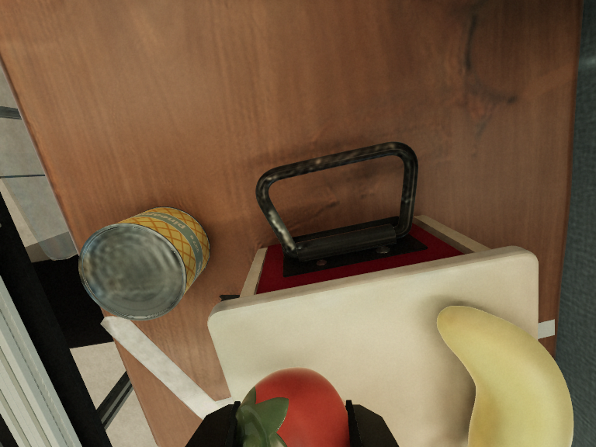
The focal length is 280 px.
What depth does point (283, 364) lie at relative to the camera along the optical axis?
0.132 meters

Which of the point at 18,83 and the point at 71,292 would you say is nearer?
the point at 18,83

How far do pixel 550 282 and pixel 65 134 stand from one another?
0.400m

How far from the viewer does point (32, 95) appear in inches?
7.61

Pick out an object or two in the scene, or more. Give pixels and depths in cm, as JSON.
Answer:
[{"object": "yellow banana", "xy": [515, 398], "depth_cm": 10.5}, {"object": "tin can", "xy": [150, 249], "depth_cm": 17.0}, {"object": "black drawer handle", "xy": [322, 247], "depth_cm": 17.1}]

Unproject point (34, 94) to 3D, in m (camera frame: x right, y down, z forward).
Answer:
(-0.183, -0.090, 0.193)

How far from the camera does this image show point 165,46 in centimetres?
18.6

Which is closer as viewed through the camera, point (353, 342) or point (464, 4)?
point (353, 342)

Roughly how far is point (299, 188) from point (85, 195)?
163 mm

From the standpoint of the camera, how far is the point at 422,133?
0.202m

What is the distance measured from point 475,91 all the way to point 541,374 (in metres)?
0.179

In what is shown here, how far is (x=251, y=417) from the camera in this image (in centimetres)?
8.2

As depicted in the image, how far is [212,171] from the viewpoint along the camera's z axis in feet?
0.683

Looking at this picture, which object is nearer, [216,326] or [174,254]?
[216,326]

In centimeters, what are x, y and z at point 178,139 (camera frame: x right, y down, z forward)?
(-8.7, -6.1, 20.2)

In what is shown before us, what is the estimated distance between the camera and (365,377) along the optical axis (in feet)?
0.441

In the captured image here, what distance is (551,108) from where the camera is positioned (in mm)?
199

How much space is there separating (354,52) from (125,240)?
0.630ft
